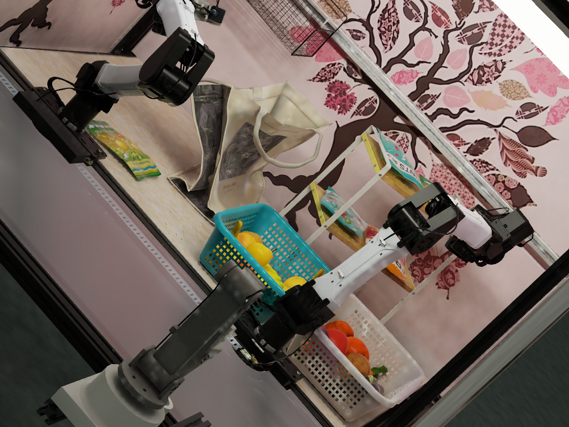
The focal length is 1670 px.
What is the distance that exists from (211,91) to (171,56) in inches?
21.56

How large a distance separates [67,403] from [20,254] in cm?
45.3

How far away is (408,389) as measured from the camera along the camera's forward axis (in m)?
3.468

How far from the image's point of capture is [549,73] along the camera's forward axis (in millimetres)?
3893

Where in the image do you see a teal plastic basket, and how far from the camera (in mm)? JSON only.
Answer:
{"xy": [256, 222], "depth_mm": 3697}

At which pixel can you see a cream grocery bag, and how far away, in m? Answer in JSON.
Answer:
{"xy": [262, 129], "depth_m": 3.742}

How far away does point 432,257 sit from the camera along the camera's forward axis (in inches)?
158.94

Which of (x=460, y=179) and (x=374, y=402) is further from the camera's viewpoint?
(x=460, y=179)

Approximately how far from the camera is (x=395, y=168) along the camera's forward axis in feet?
12.163

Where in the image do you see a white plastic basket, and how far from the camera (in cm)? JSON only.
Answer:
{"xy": [415, 374], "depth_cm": 362.2}

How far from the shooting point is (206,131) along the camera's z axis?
3.696m

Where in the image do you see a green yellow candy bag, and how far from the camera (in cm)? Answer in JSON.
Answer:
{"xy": [119, 143], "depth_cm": 357.6}

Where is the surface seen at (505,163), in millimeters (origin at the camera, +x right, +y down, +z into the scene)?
(523, -119, 3949)

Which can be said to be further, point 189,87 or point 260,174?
point 260,174

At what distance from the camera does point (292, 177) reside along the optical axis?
412.9 centimetres

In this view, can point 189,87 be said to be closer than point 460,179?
Yes

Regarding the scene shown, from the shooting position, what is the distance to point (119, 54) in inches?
164.27

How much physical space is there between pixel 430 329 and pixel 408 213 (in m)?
0.831

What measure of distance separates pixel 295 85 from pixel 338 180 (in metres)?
0.258

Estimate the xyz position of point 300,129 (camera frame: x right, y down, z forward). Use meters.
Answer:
(0.037, -0.190, 3.785)

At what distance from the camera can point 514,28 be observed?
3.913 metres

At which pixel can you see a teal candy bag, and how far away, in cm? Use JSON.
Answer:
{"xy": [354, 226], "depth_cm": 376.7}
